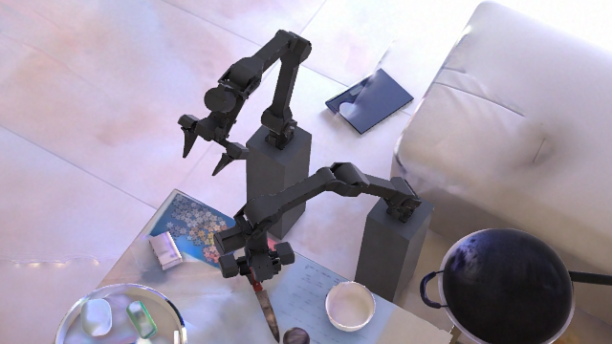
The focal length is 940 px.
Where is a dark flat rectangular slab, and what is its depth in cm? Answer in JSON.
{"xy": [359, 102], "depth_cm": 339.2}
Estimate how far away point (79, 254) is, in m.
3.012
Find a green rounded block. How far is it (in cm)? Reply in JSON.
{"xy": [141, 319], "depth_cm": 227.7}
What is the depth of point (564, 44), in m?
3.033
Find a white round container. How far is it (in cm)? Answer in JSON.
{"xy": [355, 300], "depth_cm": 242.9}
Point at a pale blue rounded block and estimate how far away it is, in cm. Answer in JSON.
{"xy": [98, 326], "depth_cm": 225.6}
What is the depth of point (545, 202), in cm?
271.5
